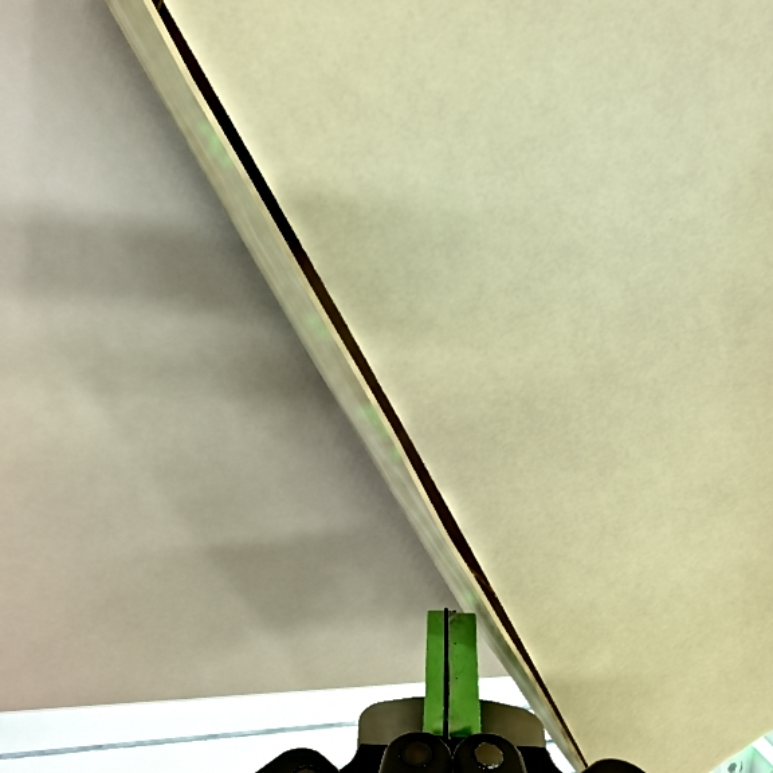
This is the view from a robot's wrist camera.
| nearest fingertip candidate pixel [63, 384] vs pixel [124, 59] | pixel [63, 384] |
